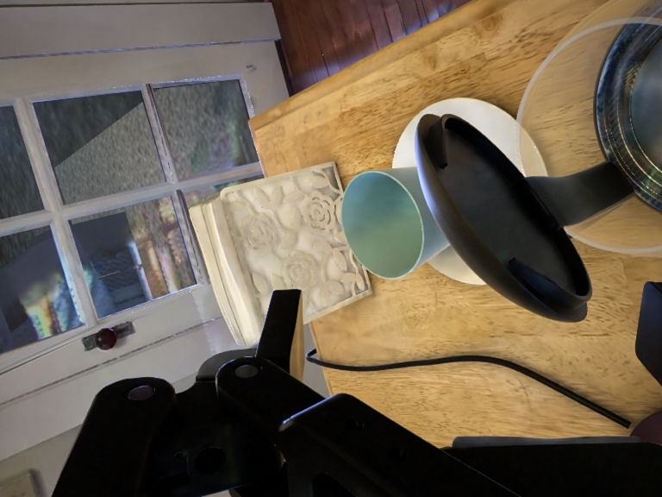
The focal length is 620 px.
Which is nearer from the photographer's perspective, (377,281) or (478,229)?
(478,229)

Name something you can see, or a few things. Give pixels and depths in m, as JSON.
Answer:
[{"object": "black power cord", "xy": [593, 405], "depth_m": 0.529}, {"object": "white napkin holder", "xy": [336, 287], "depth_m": 0.675}]

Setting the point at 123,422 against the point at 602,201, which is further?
the point at 602,201

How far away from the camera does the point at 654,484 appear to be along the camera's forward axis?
8.7 centimetres

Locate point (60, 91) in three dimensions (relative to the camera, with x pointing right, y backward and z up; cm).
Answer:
(-70.8, -161.3, 41.0)

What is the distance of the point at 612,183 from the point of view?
40.9 cm

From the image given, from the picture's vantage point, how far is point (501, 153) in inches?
12.31

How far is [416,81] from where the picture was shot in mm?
586

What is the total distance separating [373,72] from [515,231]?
1.298ft

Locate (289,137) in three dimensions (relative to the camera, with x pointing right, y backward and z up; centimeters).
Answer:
(-5.1, -74.8, 13.5)

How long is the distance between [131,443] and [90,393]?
1628 mm

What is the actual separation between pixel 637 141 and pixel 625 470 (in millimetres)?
385

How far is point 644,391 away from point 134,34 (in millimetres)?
1650

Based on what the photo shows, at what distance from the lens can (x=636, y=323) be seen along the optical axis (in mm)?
492

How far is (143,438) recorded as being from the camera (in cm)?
9.7

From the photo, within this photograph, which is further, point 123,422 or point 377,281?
point 377,281

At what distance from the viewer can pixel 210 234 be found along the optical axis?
1.957 feet

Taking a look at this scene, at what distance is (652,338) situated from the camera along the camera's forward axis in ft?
0.494
